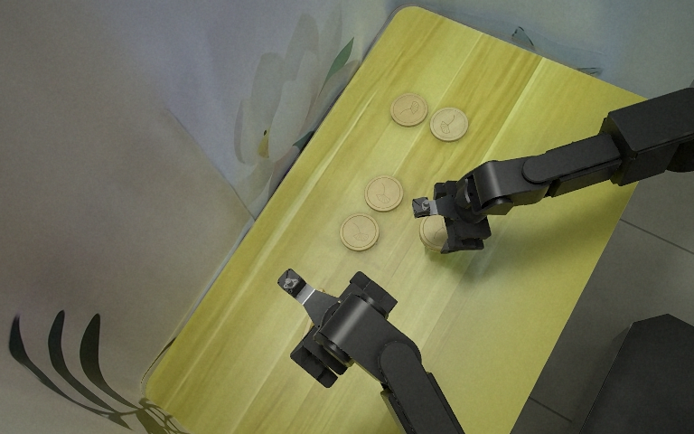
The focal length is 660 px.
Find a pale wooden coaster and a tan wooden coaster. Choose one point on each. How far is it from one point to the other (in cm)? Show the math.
Pale wooden coaster: pixel (446, 130), depth ~ 131.2 cm
Tan wooden coaster: pixel (383, 200), depth ~ 127.5 cm
Difference in the image plane ~ 18.9 cm
Depth difference = 131.2 - 127.5 = 3.7 cm
Total distance = sqrt(difference in the image plane**2 + depth difference**2) = sqrt(18.9**2 + 3.7**2) = 19.3 cm
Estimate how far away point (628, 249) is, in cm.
192.8
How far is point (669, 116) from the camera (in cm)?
98.6
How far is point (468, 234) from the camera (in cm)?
107.1
